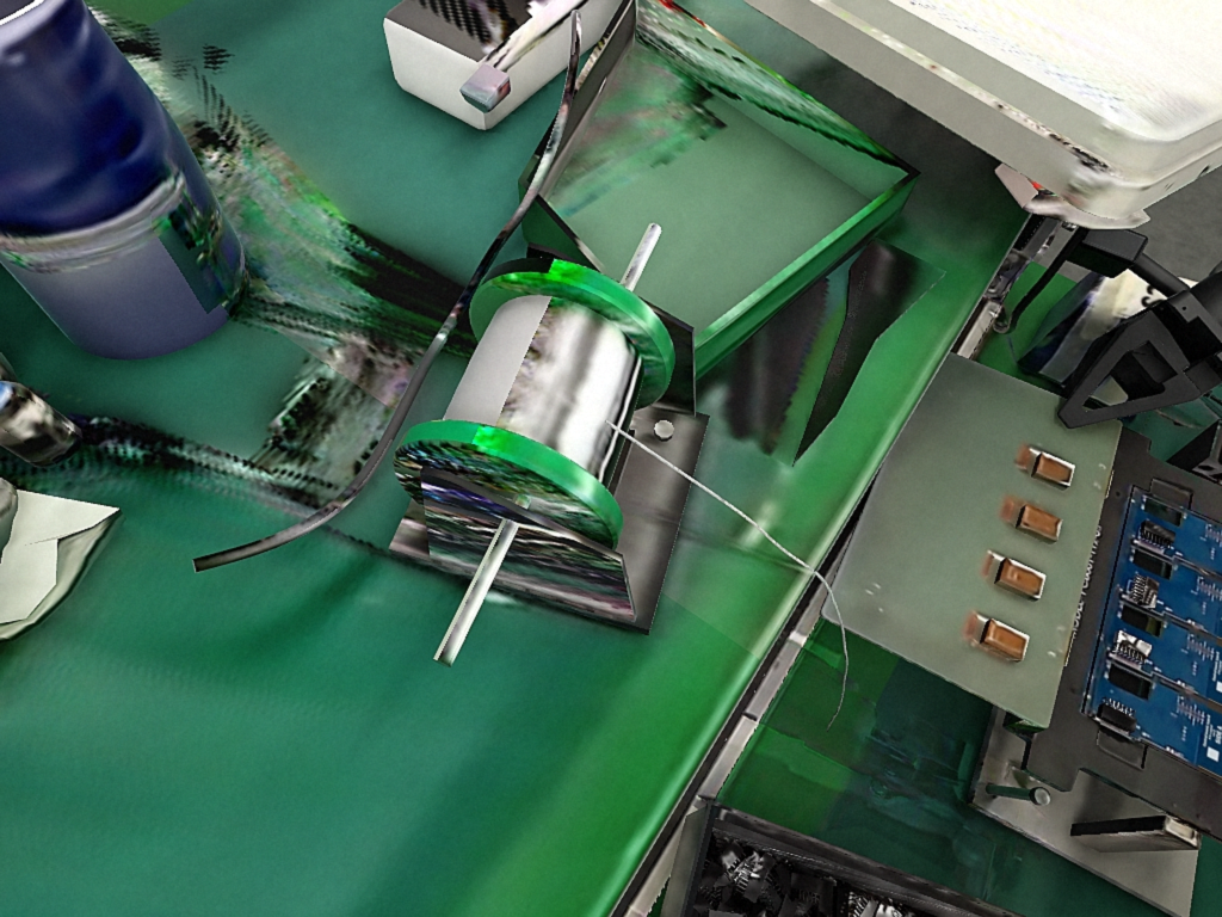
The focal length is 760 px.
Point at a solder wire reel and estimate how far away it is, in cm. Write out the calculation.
Location: (576, 362)
Edge pixels: (512, 260), (569, 611)
Size in pixels = √((569 − 512)² + (611 − 260)²) = 356 px
Physical size ≈ 10.8 cm
Depth = focal length × physical size / size in pixels = 760 × 10.8 / 356 = 23.1 cm
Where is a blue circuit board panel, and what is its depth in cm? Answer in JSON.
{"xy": [1179, 701], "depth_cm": 48.2}
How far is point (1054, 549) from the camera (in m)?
0.506
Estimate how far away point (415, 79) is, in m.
0.348
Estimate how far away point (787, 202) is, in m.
0.334
